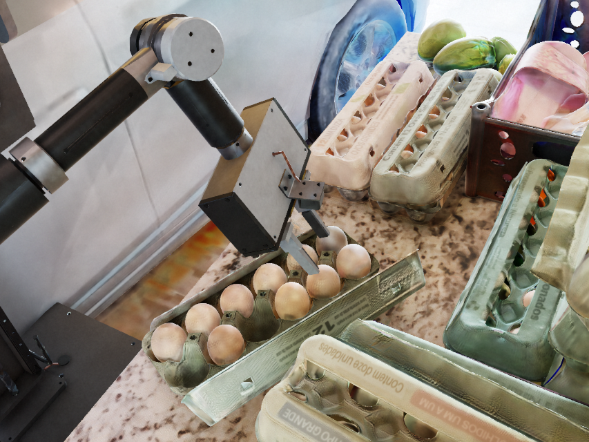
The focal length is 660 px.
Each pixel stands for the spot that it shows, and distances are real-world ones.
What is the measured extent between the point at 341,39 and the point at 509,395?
6.180 ft

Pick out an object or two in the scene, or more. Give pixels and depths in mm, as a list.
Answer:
- green egg carton [440,149]: 900 mm
- pink slide sandal [541,98]: 985 mm

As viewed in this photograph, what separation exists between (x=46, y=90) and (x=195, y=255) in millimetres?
986

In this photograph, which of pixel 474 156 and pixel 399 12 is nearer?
pixel 474 156

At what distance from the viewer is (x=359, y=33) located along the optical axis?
7.676 ft

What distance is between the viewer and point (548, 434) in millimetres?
491

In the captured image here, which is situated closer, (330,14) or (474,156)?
(474,156)

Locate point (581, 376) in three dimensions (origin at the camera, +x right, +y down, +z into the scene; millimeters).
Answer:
(257, 140, 585)

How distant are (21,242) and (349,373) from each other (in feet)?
3.851

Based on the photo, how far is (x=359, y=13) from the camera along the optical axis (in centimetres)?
226.7

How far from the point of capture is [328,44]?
7.312 feet

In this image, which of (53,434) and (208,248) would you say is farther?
(208,248)

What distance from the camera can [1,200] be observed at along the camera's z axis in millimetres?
504

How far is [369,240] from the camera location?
0.912 m

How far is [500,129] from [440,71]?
1.050 ft

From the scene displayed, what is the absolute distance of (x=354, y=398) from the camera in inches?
20.75

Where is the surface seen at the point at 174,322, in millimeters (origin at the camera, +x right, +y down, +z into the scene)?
(-146, 124, 801)

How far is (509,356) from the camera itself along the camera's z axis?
62.4 cm
